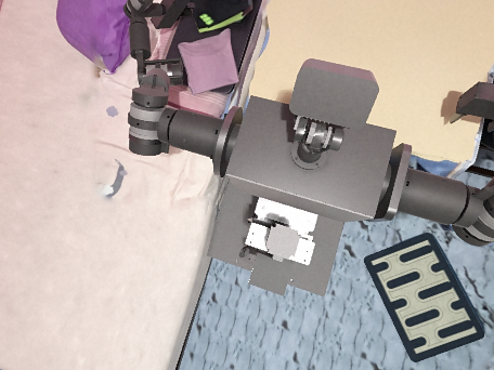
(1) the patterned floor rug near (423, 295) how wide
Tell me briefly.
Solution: About 0.36 m, judging by the image.
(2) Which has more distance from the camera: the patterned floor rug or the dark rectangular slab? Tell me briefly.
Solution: Probably the patterned floor rug.
